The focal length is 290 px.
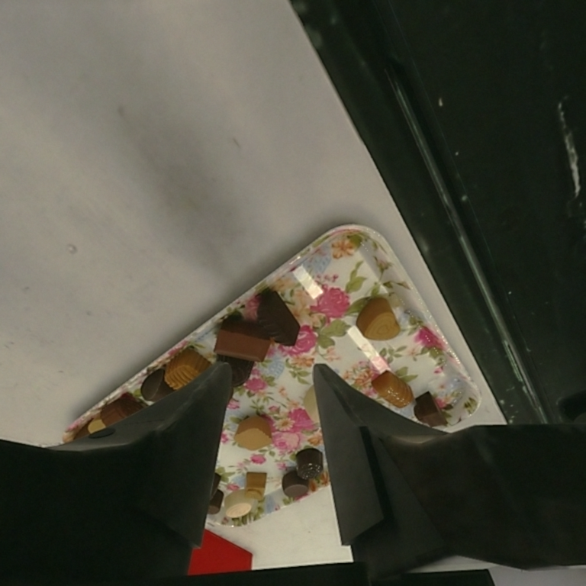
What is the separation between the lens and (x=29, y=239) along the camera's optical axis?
17.2 cm

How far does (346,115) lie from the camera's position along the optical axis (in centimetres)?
15.1

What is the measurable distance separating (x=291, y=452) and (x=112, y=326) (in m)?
0.196

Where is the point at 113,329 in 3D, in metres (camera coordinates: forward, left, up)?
(0.205, 0.129, -0.026)

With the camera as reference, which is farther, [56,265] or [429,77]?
[56,265]

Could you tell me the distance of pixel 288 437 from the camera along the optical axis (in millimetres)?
266

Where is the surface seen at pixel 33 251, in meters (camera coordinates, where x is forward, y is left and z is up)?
(0.176, 0.159, 0.026)

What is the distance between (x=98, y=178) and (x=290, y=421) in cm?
22.9

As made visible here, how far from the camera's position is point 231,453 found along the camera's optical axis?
0.893 ft

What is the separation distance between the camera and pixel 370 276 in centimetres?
19.2

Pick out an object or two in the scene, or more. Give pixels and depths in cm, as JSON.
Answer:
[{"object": "caramel chocolate", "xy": [385, 385], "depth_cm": 22.4}, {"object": "dark rectangular chocolate", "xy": [274, 309], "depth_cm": 18.1}, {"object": "dark round chocolate", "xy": [310, 466], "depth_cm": 26.3}, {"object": "brown rectangular chocolate", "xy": [252, 340], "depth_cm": 19.3}]

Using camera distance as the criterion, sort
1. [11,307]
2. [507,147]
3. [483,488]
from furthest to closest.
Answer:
1. [11,307]
2. [507,147]
3. [483,488]

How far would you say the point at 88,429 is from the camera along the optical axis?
0.222m

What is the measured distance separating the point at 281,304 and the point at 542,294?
0.194m

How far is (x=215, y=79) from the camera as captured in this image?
0.141m

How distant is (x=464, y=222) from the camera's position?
192mm

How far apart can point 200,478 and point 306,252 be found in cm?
11.8

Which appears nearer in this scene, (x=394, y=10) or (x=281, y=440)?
(x=394, y=10)
